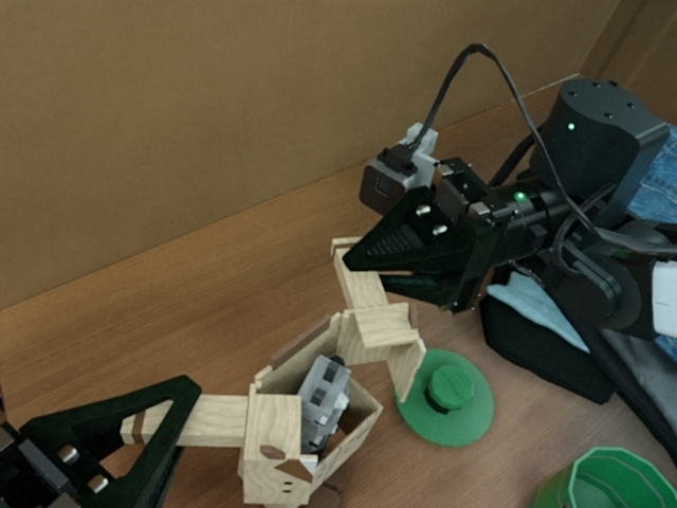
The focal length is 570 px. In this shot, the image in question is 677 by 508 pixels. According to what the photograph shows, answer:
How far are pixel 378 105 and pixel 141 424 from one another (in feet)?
1.528

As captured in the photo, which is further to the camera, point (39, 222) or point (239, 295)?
point (239, 295)

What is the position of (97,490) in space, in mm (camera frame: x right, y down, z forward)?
(-102, 100, 239)

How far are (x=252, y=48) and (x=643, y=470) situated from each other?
45.8 centimetres

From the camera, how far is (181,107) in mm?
466

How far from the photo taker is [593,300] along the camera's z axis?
37.7 cm

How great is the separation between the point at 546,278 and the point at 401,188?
125mm

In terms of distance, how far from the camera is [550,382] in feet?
1.806

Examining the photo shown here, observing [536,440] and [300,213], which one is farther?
[300,213]

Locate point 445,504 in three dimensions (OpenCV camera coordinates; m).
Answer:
(0.088, 0.205, 0.463)

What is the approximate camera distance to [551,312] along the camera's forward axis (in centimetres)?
58.0

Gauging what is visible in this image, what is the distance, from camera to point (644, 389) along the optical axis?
20.94 inches

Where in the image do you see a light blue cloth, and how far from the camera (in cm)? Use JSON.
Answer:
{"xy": [534, 301], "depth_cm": 58.1}

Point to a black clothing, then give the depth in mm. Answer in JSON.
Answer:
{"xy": [536, 346], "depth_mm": 552}

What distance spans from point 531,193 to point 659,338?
0.811 ft

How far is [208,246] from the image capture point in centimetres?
58.4

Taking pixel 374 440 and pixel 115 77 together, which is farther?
pixel 374 440

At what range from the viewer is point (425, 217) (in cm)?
39.0

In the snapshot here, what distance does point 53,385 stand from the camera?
1.527 feet
